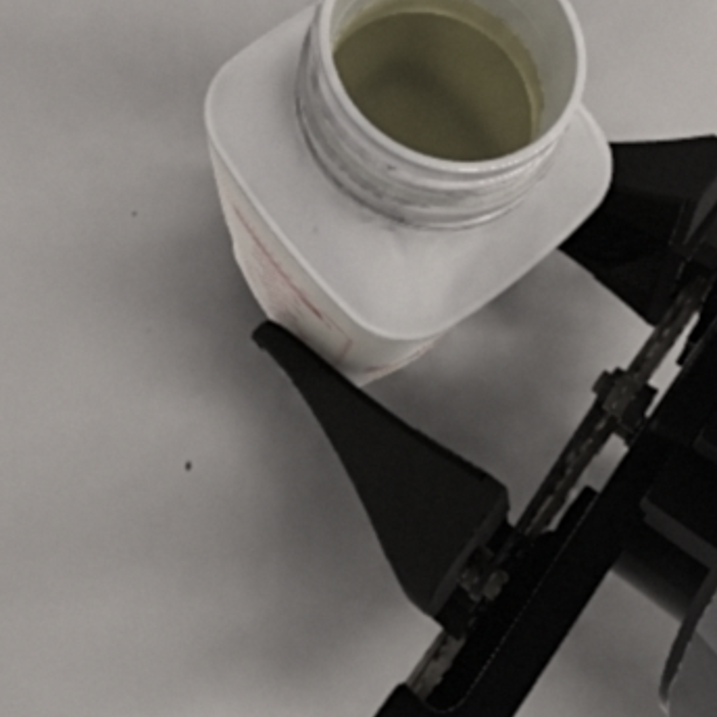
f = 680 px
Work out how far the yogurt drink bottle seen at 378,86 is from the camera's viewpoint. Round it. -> It's roughly 0.15 metres from the lens.
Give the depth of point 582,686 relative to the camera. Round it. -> It's 0.21 metres away.
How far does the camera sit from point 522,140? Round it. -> About 0.13 metres from the camera.
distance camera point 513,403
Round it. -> About 0.21 metres.
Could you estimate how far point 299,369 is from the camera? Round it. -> It's 0.15 metres away.
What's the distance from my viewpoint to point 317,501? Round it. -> I'd say 0.21 metres.
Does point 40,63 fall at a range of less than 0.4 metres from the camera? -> yes
